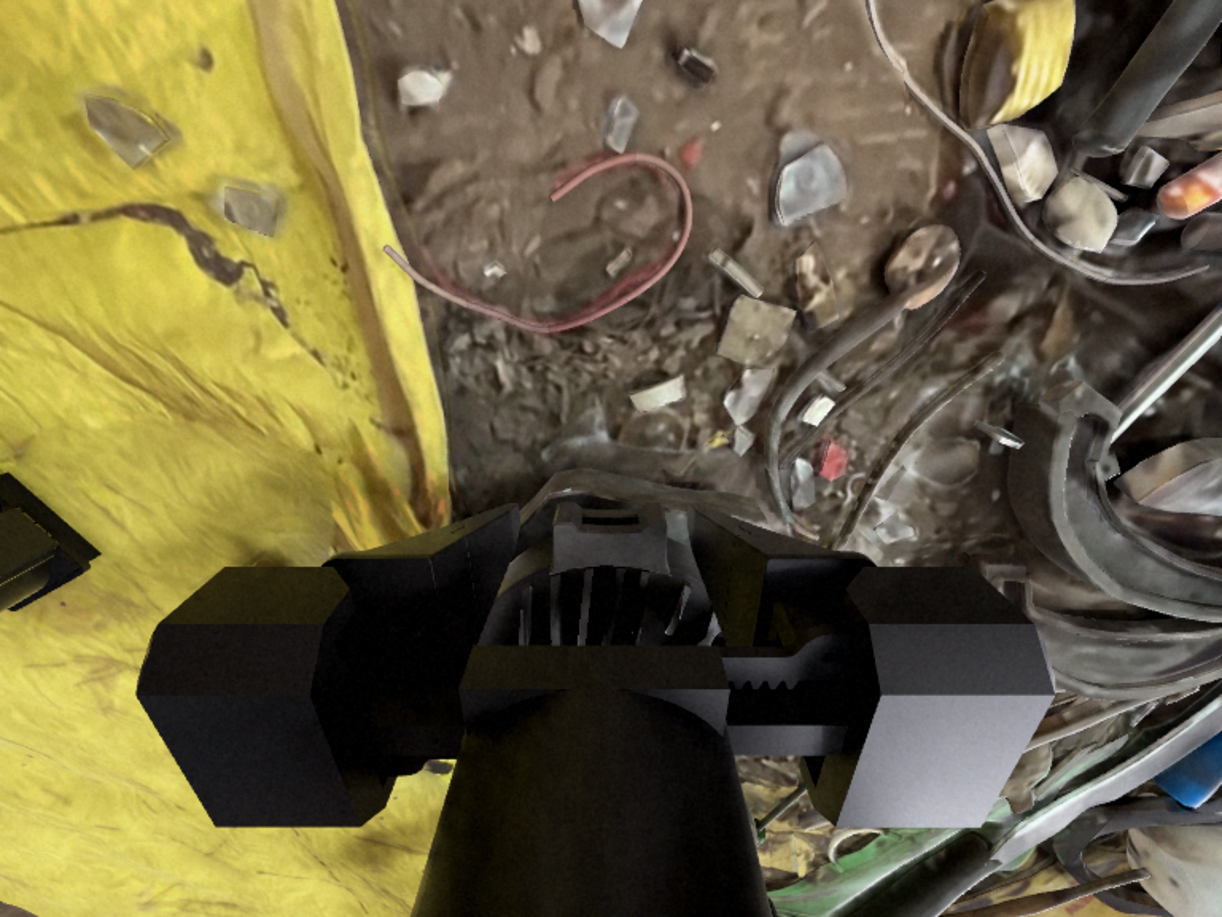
Judging from the image, the off-white chunk near (1027, 182) is about 3.0 cm long.
The dark grey curved bracket near (1070, 526) is at a depth of 21.0 cm.
The distance from the camera to the pinkish red wire near (669, 169) comes out to 18.8 cm.
The vector from the long dark tube near (1192, 32) to the pinkish red wire near (669, 169) has a length of 17.4 cm.
